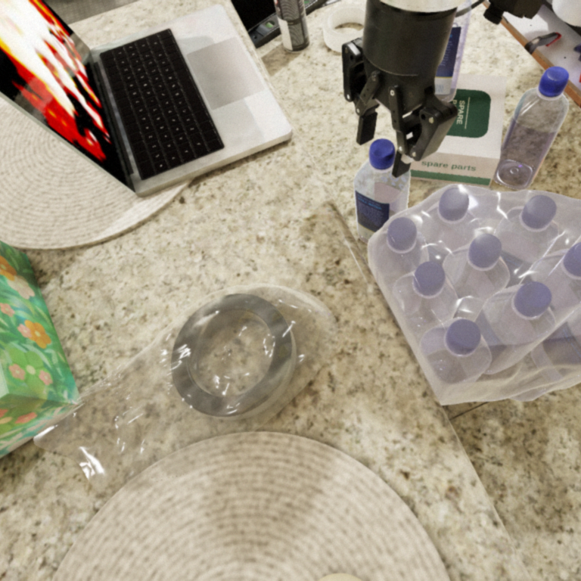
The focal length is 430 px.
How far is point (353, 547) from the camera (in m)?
0.372
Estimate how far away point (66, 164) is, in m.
0.585
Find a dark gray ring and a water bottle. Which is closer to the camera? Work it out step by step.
Dark gray ring: pixel (228, 352), depth ≈ 42.4 cm
Water bottle: pixel (529, 155), depth ≈ 58.2 cm
Comparison: 42.4 < 58.2
Answer: dark gray ring
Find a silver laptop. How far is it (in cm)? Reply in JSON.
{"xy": [180, 102], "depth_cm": 60.3}
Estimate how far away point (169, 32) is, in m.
0.670
